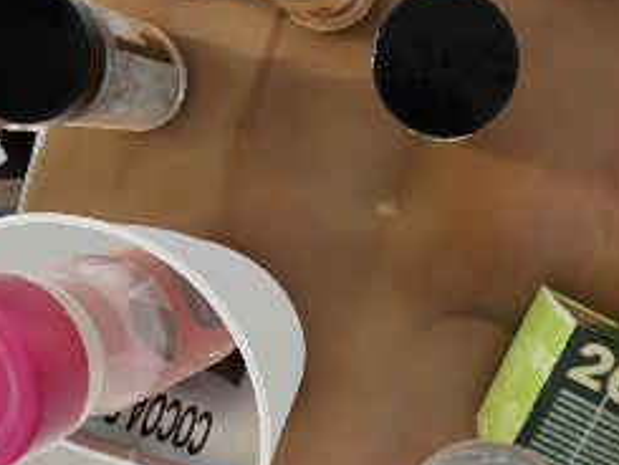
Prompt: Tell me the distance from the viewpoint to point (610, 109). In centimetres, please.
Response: 30.5 centimetres

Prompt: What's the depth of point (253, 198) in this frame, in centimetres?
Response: 33.8 centimetres

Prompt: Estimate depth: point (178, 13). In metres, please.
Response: 0.336 metres

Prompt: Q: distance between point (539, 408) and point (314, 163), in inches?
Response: 5.7 inches

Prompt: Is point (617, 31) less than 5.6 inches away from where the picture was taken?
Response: no

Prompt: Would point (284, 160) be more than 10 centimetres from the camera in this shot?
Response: yes

